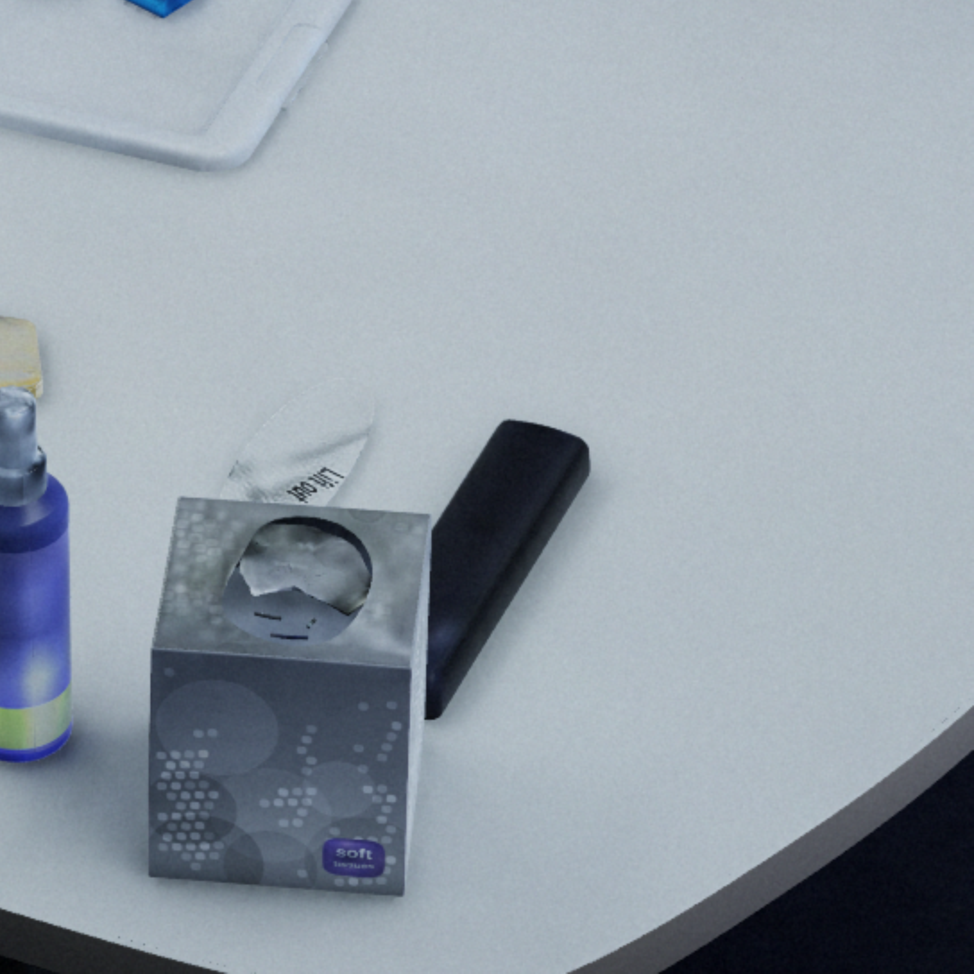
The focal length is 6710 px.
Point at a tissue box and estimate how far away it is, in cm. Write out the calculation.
Position in the image: (296, 745)
Edges: (274, 886), (300, 505)
Apparent span = √((300 − 274)² + (886 − 505)²) = 382 px
Actual span ≈ 16.9 cm
Depth = focal length × actual span ÷ apparent span = 6710 × 16.9 ÷ 382 = 296.9 cm
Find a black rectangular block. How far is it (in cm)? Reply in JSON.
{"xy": [482, 534], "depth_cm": 315.3}
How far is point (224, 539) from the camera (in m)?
2.979
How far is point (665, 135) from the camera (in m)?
3.456
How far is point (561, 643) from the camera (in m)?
3.121
